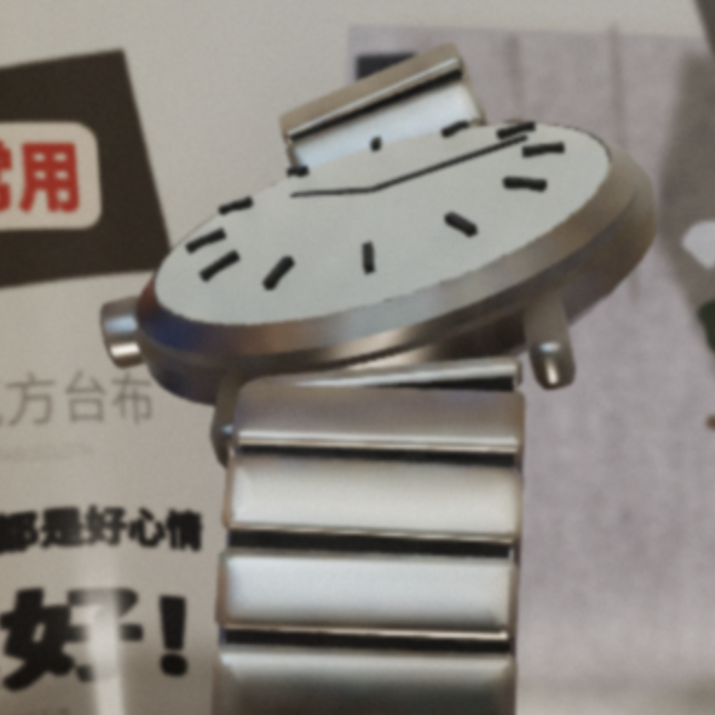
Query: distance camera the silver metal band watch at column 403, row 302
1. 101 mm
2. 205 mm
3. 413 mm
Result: 1
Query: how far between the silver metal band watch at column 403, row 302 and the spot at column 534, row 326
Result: 8 mm.
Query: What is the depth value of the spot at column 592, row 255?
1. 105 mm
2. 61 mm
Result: 1
